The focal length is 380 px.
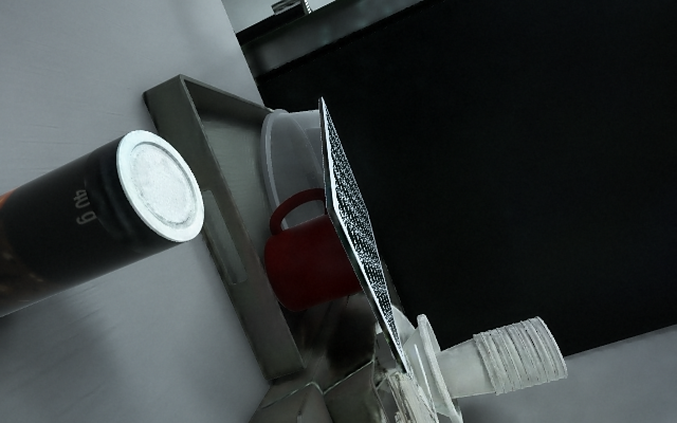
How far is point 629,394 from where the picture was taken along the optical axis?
0.571 m

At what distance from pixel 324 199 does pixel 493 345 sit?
325mm

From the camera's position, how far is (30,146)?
19.3 centimetres

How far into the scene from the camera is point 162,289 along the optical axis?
24.5cm

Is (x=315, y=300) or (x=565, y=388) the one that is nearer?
(x=315, y=300)

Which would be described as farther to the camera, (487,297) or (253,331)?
(487,297)

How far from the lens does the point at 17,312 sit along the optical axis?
159 mm

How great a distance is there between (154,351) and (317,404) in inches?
5.39

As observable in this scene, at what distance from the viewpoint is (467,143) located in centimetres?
65.8

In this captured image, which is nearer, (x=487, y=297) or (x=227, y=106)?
(x=227, y=106)

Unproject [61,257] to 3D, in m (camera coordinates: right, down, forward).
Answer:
(-0.087, 0.014, 0.120)

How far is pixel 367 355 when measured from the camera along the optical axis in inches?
13.51

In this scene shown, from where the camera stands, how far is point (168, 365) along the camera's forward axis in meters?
0.227

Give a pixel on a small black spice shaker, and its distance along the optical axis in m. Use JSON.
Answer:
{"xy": [35, 225], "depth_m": 0.117}

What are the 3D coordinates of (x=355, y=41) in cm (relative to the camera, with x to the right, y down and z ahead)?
(3.0, -29.3, 65.9)

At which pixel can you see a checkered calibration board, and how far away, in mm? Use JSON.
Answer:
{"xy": [357, 262], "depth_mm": 290}

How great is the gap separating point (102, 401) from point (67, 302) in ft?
0.161

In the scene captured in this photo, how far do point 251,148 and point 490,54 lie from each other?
43.0 cm

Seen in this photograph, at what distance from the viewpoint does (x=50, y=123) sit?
21.0 cm
